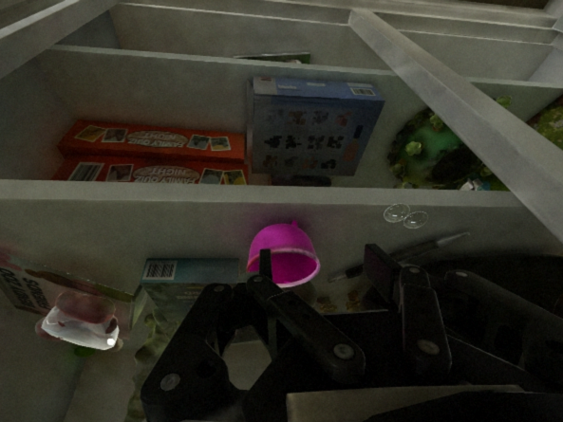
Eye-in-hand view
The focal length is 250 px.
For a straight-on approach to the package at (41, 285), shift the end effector 25.3 cm to the left and 5.7 cm down.
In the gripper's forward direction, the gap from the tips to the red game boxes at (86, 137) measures 26.0 cm.
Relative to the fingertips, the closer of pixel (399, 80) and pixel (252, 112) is pixel (252, 112).
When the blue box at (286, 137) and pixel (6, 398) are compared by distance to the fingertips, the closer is the blue box at (286, 137).
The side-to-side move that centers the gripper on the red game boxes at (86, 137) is 30.7 cm to the left.
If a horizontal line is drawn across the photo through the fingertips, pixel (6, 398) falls below it.
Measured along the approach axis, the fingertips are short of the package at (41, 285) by 6.2 cm.
